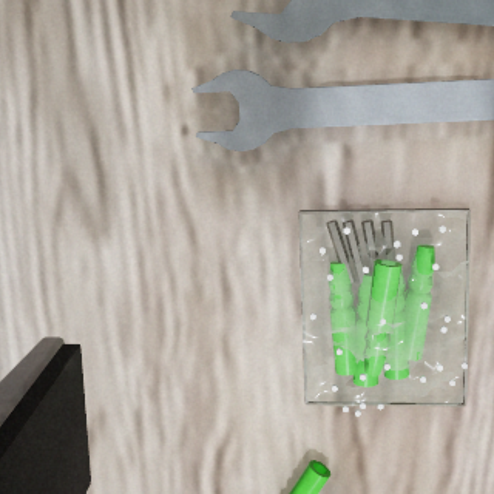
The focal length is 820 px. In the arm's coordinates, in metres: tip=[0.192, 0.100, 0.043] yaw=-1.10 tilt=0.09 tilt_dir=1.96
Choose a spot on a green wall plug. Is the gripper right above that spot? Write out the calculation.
Green wall plug: at (312, 471)
Where the gripper would land: (338, 327)
Error right in the picture ~ -0.007 m
Error up in the picture ~ -0.042 m
Picture right, in the arm's axes = (cos(yaw), sin(yaw)) = (cos(-1.10), sin(-1.10)) = (0.454, -0.891)
Picture up, in the arm's axes = (-sin(yaw), cos(yaw)) = (0.891, 0.454)
Move = error right * picture right + error up * picture up = -0.007 * (0.454, -0.891) + (-0.042) * (0.891, 0.454) = (-0.041, -0.013) m
Target = tip + move = (0.192, 0.100) + (-0.041, -0.013) = (0.151, 0.087) m
Distance to move = sqrt((-0.041)**2 + (-0.013)**2) = 0.043 m
Lined up (within 0.02 m)? 0.043 >= 0.02, so no
